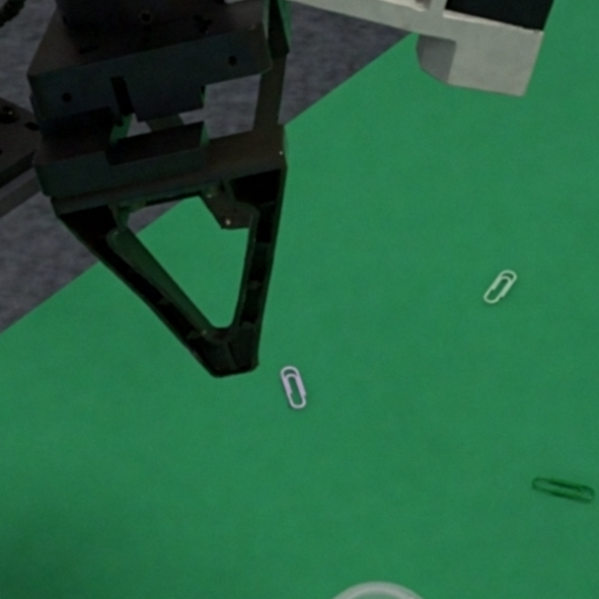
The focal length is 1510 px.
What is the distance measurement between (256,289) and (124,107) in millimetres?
64

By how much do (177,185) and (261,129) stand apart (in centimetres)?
2.9

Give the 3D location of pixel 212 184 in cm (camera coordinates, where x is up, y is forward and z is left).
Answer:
(2.9, 38.7, 2.2)

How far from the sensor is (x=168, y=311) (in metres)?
0.426

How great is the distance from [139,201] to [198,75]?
0.036 metres

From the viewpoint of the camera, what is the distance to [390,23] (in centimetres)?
41.6

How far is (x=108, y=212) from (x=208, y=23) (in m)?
0.057

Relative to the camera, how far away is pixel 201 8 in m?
0.409

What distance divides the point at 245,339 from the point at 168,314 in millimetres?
24

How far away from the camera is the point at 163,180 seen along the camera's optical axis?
386 mm

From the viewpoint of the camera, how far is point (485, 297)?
77.5 cm

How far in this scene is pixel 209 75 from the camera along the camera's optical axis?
391 millimetres

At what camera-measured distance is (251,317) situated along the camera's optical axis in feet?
1.405

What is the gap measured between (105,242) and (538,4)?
13.6 centimetres

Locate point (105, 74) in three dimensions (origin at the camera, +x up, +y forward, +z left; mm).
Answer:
(58, 391, 50)

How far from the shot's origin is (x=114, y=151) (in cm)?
39.2

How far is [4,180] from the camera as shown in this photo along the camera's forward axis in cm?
82.9

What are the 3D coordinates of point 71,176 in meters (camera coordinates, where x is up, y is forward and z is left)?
(0.031, 0.385, 0.058)
